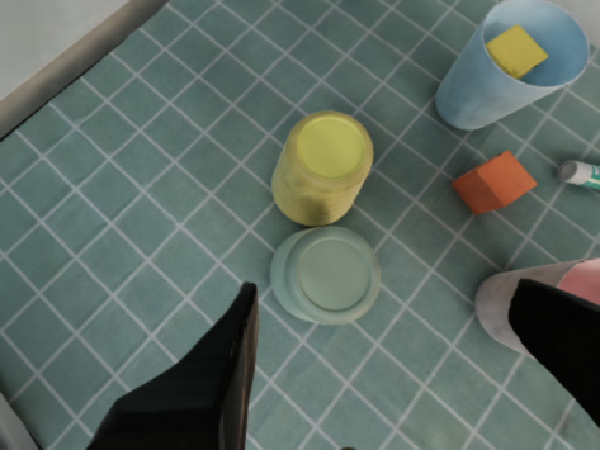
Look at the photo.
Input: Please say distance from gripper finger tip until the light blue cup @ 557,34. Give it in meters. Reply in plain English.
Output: Right now, the light blue cup @ 557,34 is 0.26 m from the gripper tips.
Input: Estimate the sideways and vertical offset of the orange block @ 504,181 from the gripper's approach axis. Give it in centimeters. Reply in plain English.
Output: The in-plane displacement from the gripper axis to the orange block @ 504,181 amounts to 14 cm to the right and 2 cm up.
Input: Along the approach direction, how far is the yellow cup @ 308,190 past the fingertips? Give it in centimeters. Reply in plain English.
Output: The approach depth from the fingertips to the yellow cup @ 308,190 is about 8 cm.
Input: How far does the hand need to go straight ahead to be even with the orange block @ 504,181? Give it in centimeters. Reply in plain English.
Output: For the fingertips to be even with the orange block @ 504,181, the arm must advance 13 cm.
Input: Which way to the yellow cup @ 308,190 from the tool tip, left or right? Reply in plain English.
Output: Compared with the jaws, the yellow cup @ 308,190 is off to the left.
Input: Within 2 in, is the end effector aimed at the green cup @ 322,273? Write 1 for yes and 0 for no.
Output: 1
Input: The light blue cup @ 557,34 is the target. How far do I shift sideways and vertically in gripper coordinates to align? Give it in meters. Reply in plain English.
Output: The alignment correction needed for the light blue cup @ 557,34 in the end effector's frame is 0.17 m to the right and 0.13 m up.
